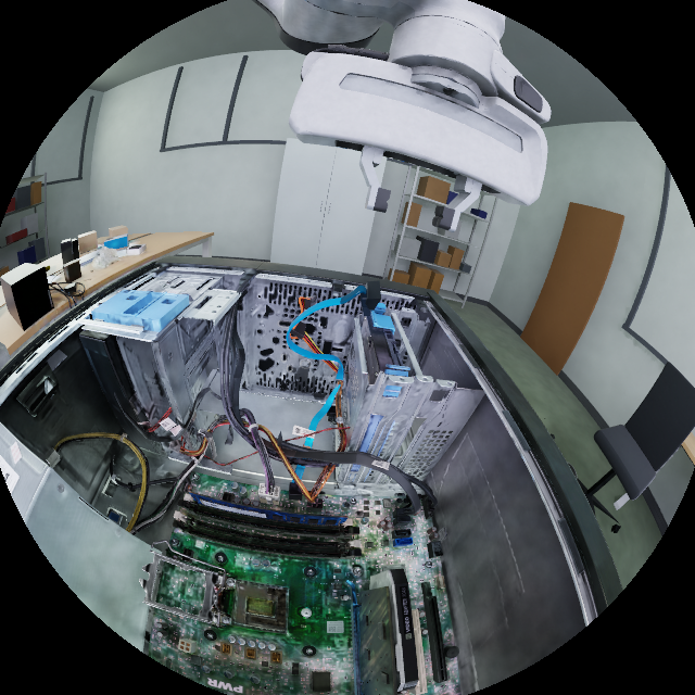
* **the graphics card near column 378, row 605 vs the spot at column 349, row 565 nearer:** The graphics card near column 378, row 605
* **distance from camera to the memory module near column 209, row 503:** 16.3 centimeters
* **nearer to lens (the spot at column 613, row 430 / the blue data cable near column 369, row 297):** The blue data cable near column 369, row 297
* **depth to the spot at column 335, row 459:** 19.0 centimeters
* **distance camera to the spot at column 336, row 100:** 10.9 centimeters
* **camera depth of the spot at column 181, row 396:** 18.6 centimeters
